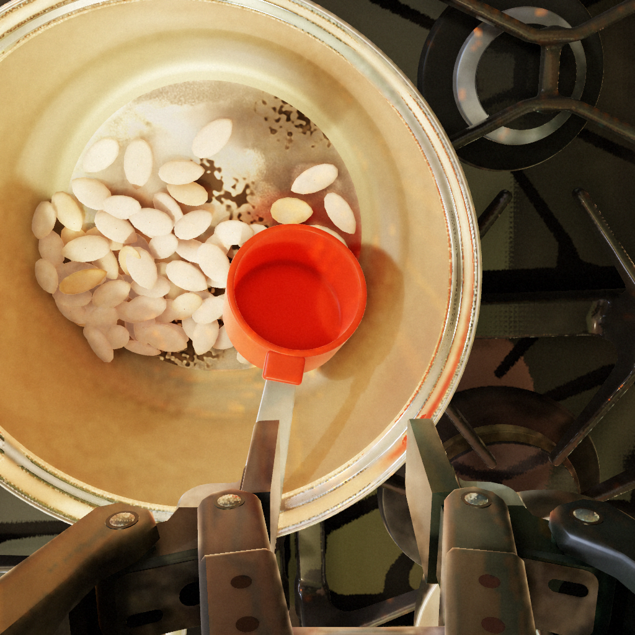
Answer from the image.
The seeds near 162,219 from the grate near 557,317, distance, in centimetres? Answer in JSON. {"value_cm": 19.3}
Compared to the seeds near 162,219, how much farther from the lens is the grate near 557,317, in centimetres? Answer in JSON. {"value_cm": 6.2}
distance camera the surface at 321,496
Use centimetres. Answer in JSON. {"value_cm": 24.2}
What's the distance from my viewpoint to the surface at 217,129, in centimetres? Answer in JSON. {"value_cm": 27.1}
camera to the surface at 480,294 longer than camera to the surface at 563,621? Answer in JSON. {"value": true}
